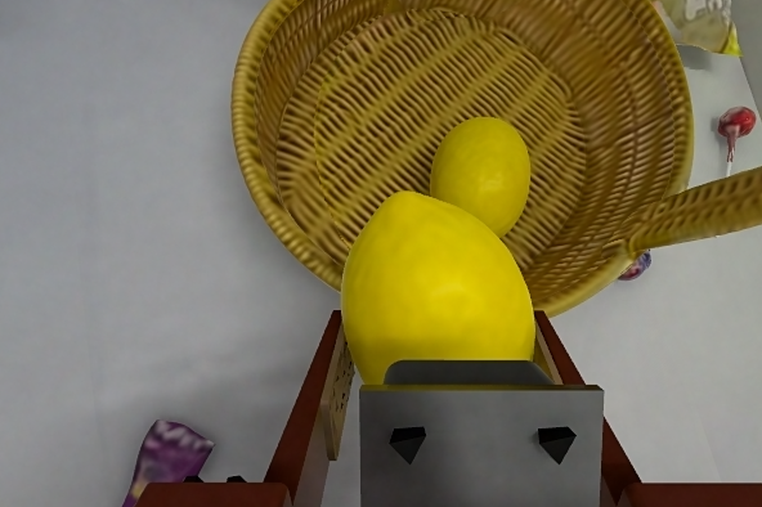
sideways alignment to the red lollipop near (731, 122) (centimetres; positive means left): -25
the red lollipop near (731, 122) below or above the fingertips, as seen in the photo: above
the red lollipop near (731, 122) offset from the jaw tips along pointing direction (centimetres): 25
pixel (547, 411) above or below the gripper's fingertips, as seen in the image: below
